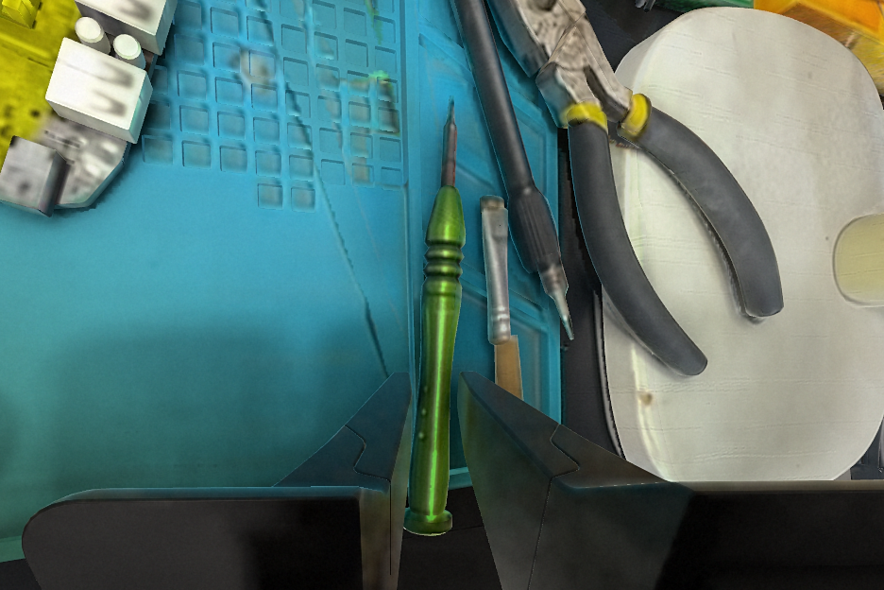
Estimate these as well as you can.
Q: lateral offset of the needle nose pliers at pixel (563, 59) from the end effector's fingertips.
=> right by 3.6 centimetres
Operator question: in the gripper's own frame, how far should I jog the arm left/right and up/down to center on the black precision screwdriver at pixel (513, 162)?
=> right by 2.4 centimetres and up by 5.4 centimetres
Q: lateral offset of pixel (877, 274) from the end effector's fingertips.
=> right by 16.3 centimetres
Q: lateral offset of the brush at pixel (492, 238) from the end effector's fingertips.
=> right by 1.7 centimetres
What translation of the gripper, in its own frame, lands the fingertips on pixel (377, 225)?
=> left by 1.4 centimetres, up by 3.9 centimetres and forward by 2.3 centimetres
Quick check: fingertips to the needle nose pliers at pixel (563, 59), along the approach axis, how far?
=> 3.9 centimetres
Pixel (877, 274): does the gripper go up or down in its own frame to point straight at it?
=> up
